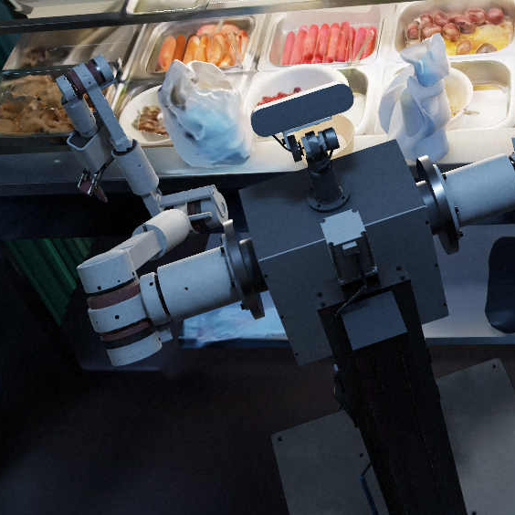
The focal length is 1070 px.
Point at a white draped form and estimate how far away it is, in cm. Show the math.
Position in the image: (418, 100)
Endpoints: (381, 97), (447, 97)
Apparent span = 447 − 381 = 66 px
Physical span ≈ 14.8 cm
Distance = focal length × physical span / apparent span = 1070 × 14.8 / 66 = 239.9 cm
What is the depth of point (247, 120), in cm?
245.3
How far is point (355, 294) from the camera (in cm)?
150.3
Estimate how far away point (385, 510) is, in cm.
225.2
